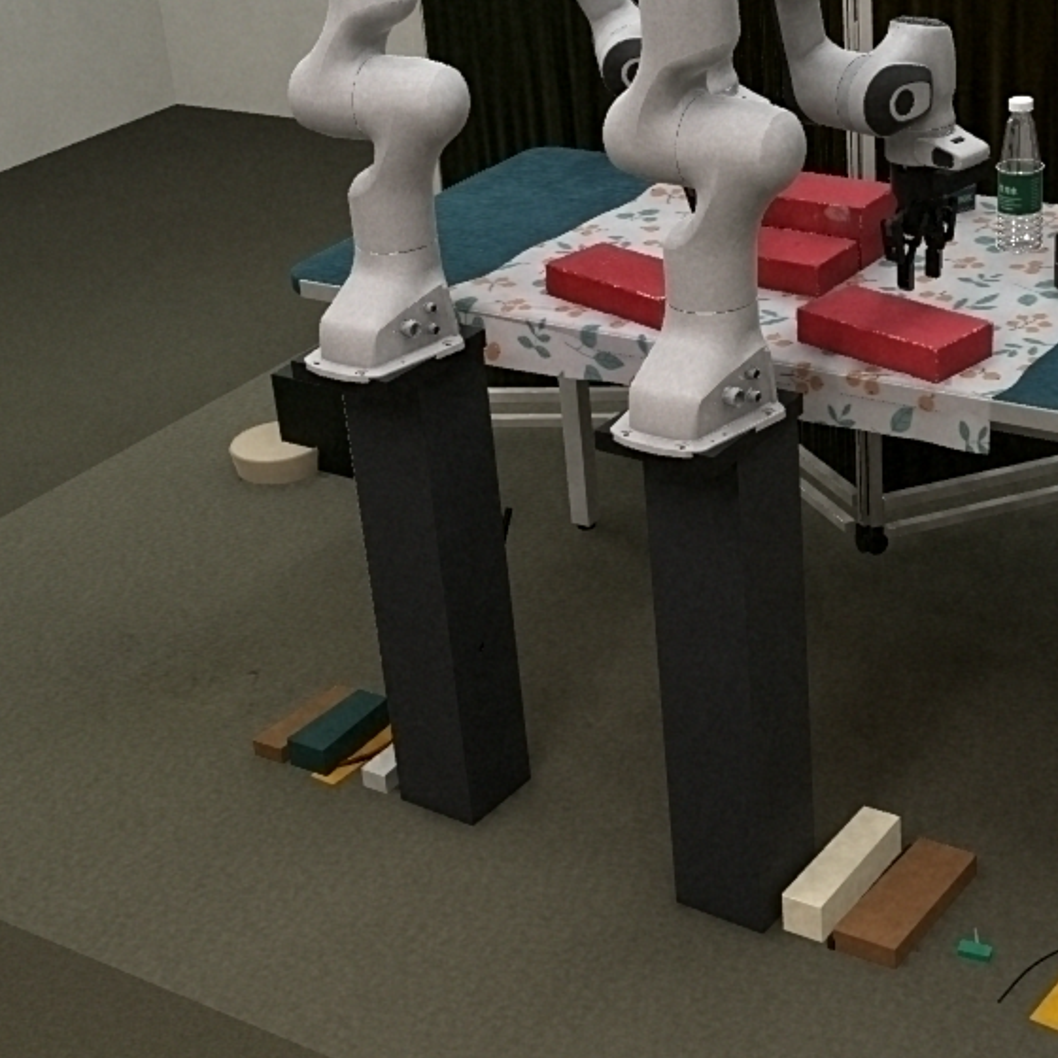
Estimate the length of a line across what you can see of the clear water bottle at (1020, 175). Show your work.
True size: about 22.3 cm
Opposite edges: (1020, 96), (1020, 252)
Size in pixels = 252 - 96 = 156 px
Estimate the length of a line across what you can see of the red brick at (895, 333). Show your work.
True size: about 25.8 cm
Opposite edges: (799, 307), (987, 358)
Size in pixels = sqrt((987 - 799)^2 + (358 - 307)^2) = 195 px
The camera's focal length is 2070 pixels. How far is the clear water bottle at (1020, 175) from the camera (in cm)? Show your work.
Distance from the camera = focal length * true size / size in pixels = 2070 * 22.3 / 156 = 295.9 cm
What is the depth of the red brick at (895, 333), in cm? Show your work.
Distance from the camera = focal length * true size / size in pixels = 2070 * 25.8 / 195 = 273.9 cm
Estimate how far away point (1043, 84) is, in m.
3.463
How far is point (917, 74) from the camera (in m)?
2.519
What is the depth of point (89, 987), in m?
2.779
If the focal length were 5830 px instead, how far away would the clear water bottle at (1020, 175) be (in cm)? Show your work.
Distance from the camera = focal length * true size / size in pixels = 5830 * 22.3 / 156 = 833.4 cm
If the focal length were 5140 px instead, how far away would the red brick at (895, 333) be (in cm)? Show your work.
Distance from the camera = focal length * true size / size in pixels = 5140 * 25.8 / 195 = 680.1 cm
